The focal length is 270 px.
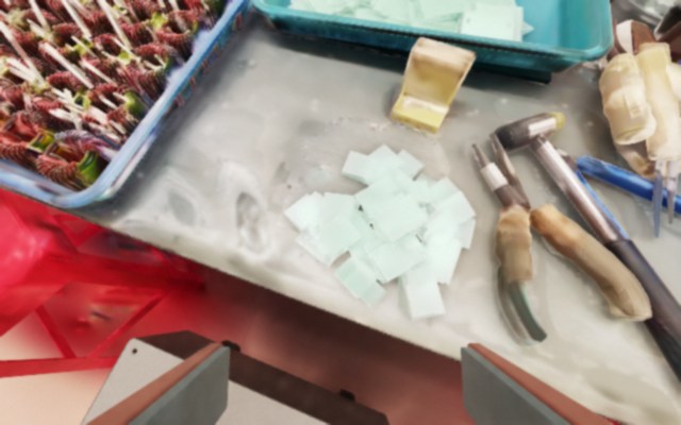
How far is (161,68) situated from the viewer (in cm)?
22.6

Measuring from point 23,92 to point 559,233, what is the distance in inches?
17.05

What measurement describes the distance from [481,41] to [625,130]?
133 mm

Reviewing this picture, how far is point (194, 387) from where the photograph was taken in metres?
0.068

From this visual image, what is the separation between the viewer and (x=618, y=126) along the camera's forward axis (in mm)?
213

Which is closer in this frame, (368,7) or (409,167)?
(409,167)

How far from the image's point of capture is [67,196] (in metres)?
0.197

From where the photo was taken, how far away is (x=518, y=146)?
22.8cm

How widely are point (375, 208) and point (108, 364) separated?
1060mm

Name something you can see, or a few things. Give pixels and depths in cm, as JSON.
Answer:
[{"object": "green spacer", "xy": [394, 222], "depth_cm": 20.0}, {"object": "small yellow block", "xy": [426, 96], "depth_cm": 25.2}, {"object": "brown handled pliers", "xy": [605, 267], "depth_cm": 18.7}]

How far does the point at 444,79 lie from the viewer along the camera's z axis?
22.9cm

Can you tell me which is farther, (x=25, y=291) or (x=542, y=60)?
(x=25, y=291)

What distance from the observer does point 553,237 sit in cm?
20.1

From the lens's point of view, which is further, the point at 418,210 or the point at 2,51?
the point at 2,51

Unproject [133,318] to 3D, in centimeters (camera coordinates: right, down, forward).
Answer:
(-59.2, 30.3, 76.2)

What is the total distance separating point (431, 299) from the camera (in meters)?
0.191

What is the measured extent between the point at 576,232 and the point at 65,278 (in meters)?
0.803

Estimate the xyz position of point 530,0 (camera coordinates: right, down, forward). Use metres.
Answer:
(0.207, -0.231, 0.290)
